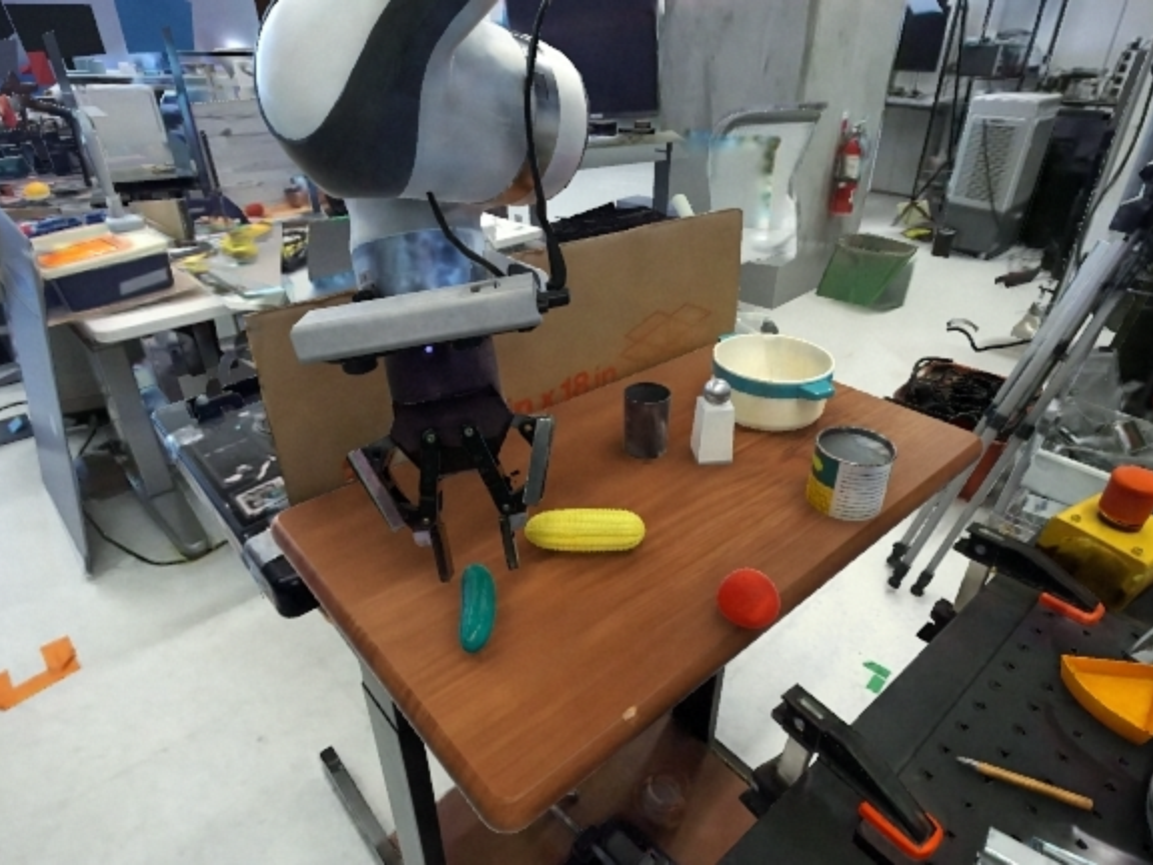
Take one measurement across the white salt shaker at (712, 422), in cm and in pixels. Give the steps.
Actual span ≈ 8.2 cm
Opposite edges: (710, 464), (715, 378)
Apparent span = √((715 − 710)² + (464 − 378)²) = 86 px
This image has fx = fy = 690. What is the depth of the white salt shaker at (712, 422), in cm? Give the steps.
Distance from the camera = focal length × actual span ÷ apparent span = 690 × 8.2 ÷ 86 = 65.8 cm
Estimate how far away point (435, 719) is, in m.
0.41
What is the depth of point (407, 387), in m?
0.44
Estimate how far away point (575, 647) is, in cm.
45.6
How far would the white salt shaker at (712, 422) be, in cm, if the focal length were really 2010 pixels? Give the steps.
Distance from the camera = focal length × actual span ÷ apparent span = 2010 × 8.2 ÷ 86 = 191.7 cm
